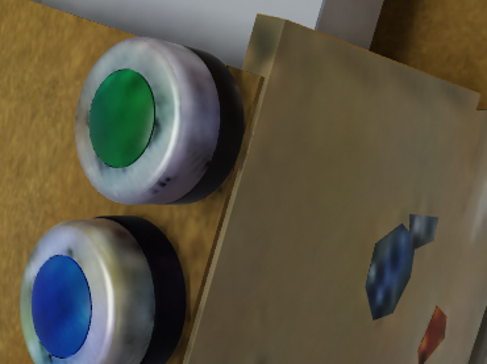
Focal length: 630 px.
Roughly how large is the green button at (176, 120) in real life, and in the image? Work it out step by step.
Physical size ~ 7.4 cm
Edges: (75, 120), (244, 120)
Size in pixels = 244 - 75 = 169 px
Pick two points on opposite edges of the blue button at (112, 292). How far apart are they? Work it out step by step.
Physical size ~ 7.6 cm
Edges: (19, 292), (185, 292)
Size in pixels = 185 - 19 = 166 px
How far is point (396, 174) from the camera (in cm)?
37.0
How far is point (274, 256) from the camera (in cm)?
29.9
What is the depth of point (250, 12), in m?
0.412
